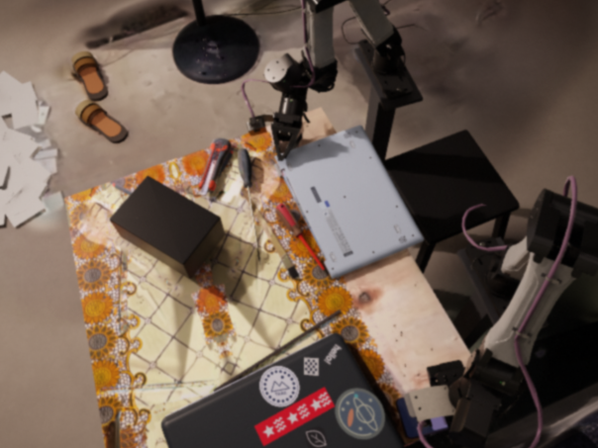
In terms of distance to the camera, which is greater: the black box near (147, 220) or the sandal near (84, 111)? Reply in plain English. The sandal sits farther back.
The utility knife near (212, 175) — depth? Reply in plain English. Somewhere near 1.34 meters.
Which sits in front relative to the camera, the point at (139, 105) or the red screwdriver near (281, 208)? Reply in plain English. It looks like the red screwdriver near (281, 208) is nearer.
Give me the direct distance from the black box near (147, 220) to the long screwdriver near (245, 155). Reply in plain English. roughly 0.28 meters
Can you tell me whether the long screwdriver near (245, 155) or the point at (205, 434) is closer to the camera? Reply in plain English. The point at (205, 434) is closer.
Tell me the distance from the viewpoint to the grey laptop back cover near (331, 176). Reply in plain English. Roughly 1.31 meters.
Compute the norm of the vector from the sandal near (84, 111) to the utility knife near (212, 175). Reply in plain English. Close to 1.44 meters.
